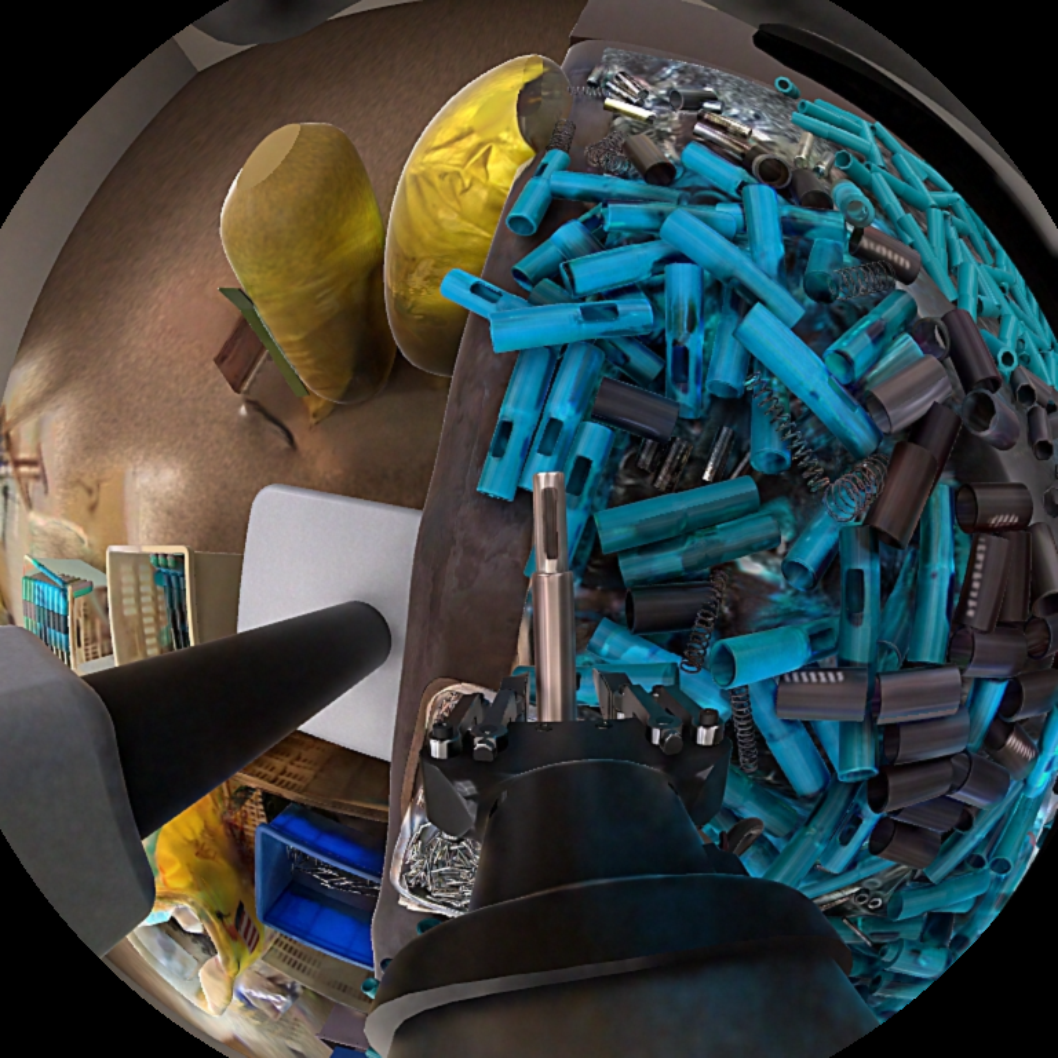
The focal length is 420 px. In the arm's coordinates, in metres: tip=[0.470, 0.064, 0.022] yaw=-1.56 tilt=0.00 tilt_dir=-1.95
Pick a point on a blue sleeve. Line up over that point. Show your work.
Blue sleeve: pixel (535, 387)
Where the gripper would land: (555, 639)
Gap right in the picture ≈ -0.009 m
Gap up in the picture ≈ 0.185 m
Picture right, in the arm's axes = (cos(yaw), sin(yaw)) = (cos(-1.56), sin(-1.56)) = (0.011, -1.000)
Picture up, in the arm's axes = (-sin(yaw), cos(yaw)) = (1.000, 0.011)
Move = gap right · picture right + gap up · picture up = -0.009 · (0.011, -1.000) + 0.185 · (1.000, 0.011) = (0.185, 0.011) m
Target = tip + move = (0.470, 0.064) + (0.185, 0.011) = (0.655, 0.075) m
Distance to move = √(0.185² + 0.011²) = 0.185 m
Lined up before the move (within 0.02 m)? 0.185 ≥ 0.02, so no
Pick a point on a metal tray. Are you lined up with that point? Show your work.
Metal tray: pixel (412, 823)
Where the gripper would land: (555, 639)
Gap right in the picture ≈ -0.122 m
Gap up in the picture ≈ -0.159 m
Picture right, in the arm's axes = (cos(yaw), sin(yaw)) = (cos(-1.56), sin(-1.56)) = (0.011, -1.000)
Picture up, in the arm's axes = (-sin(yaw), cos(yaw)) = (1.000, 0.011)
Move = gap right · picture right + gap up · picture up = -0.122 · (0.011, -1.000) + (-0.159) · (1.000, 0.011) = (-0.160, 0.120) m
Target = tip + move = (0.470, 0.064) + (-0.160, 0.120) = (0.310, 0.184) m
Distance to move = √((-0.160)² + 0.120²) = 0.200 m
Lined up (within 0.02 m)? 0.200 ≥ 0.02, so no
